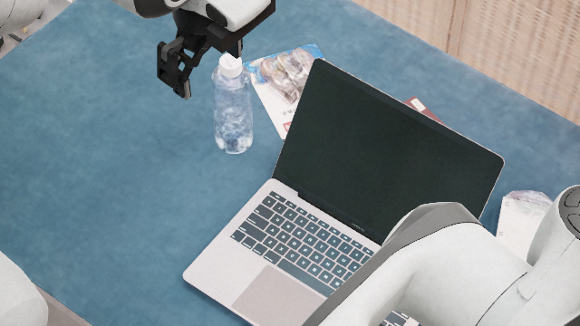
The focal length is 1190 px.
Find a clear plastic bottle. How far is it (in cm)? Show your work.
Pixel: (235, 135)
Opposite edges: (213, 110), (252, 108)
Size in the image = sqrt((252 - 213)^2 + (110 - 108)^2) = 39 px
True size: about 5.7 cm
Distance = focal length * true size / size in the image = 1190 * 5.7 / 39 = 173.9 cm
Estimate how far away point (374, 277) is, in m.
0.915
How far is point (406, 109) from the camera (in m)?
1.608
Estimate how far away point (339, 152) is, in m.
1.679
